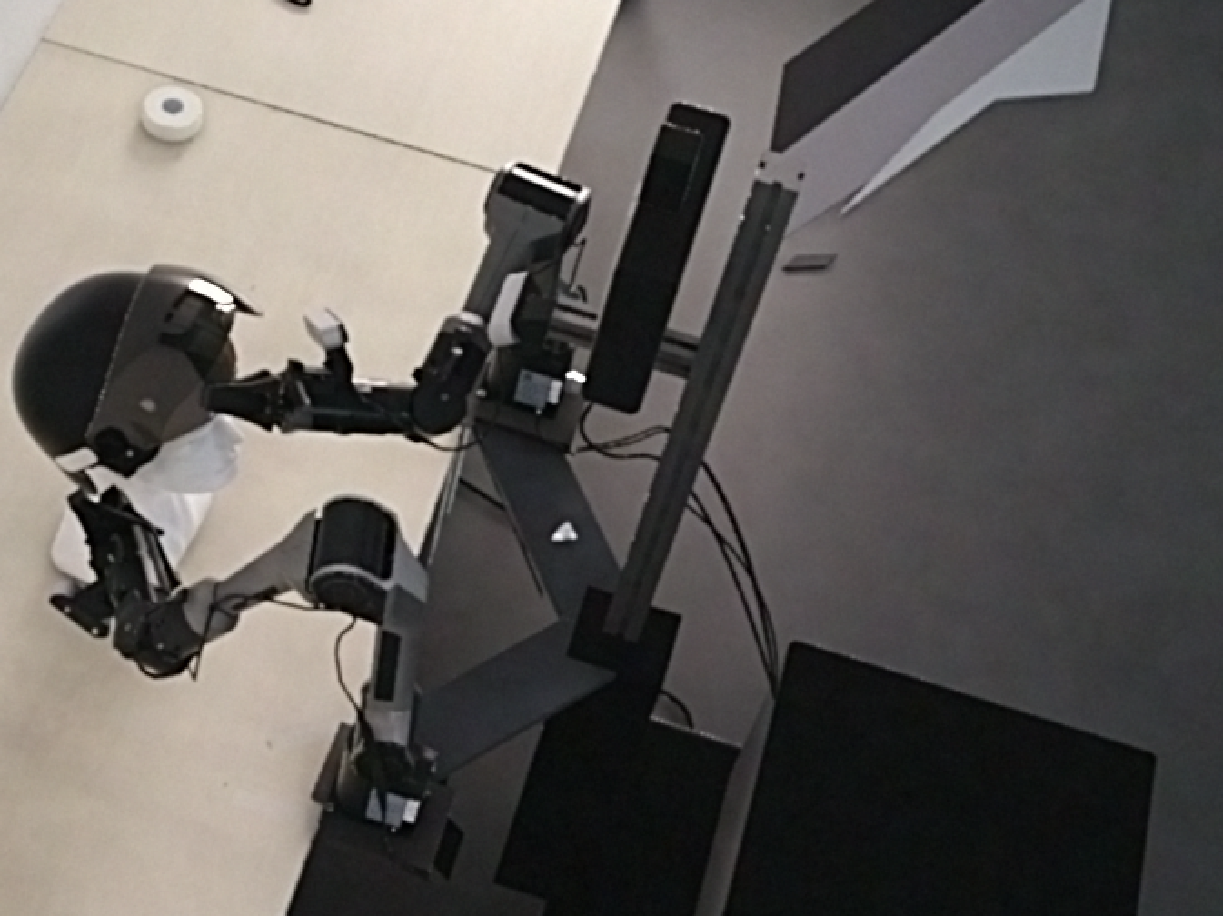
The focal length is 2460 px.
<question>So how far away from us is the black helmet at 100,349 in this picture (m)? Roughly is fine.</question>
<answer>2.4 m</answer>
